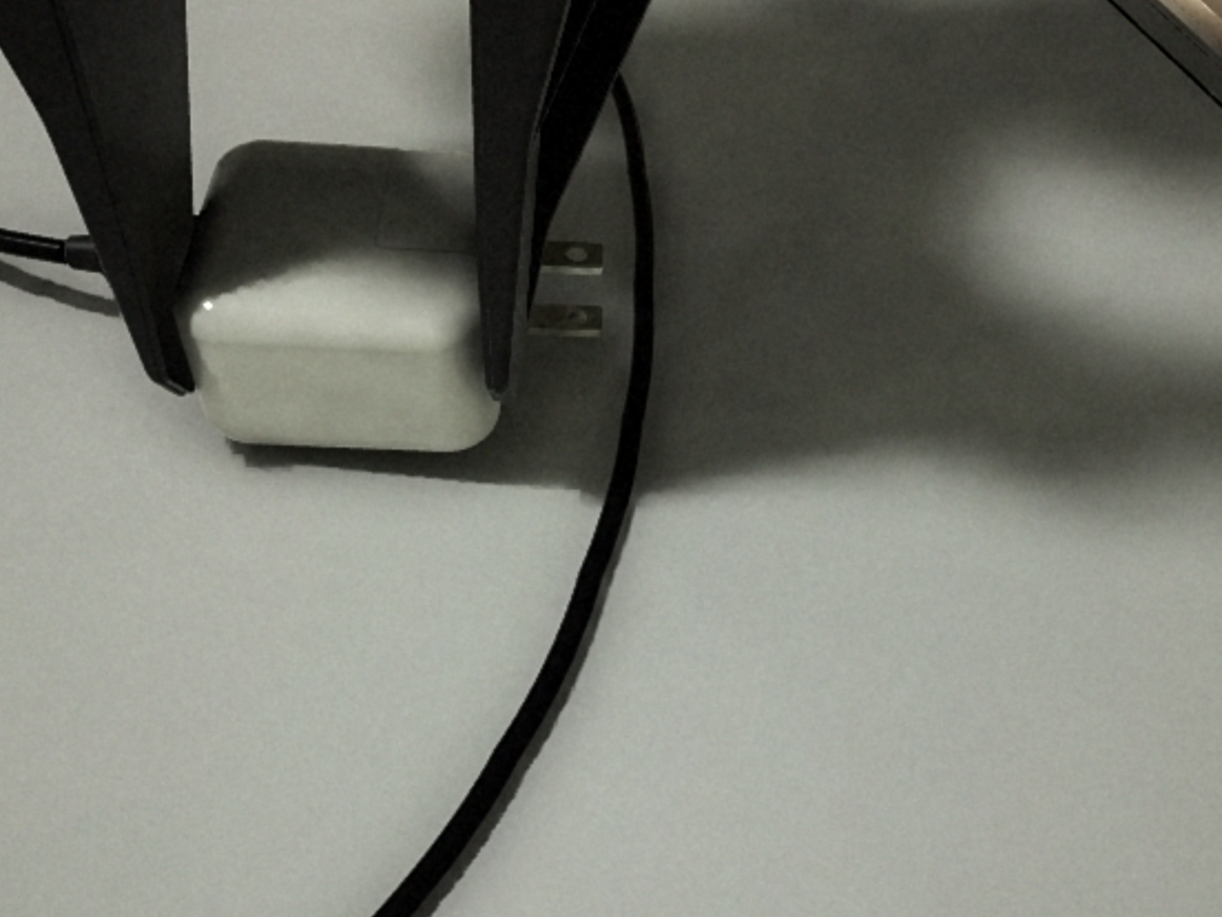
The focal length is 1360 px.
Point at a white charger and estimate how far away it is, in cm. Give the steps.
Position in the image: (353, 275)
Edges: (332, 447), (344, 144)
Size in the image = √((344 − 332)² + (447 − 144)²) = 303 px
Actual size ≈ 4.8 cm
Depth = focal length × actual size / size in the image = 1360 × 4.8 / 303 = 21.5 cm
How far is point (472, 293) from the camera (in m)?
0.198
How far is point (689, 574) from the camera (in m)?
0.216
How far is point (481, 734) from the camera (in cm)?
19.1
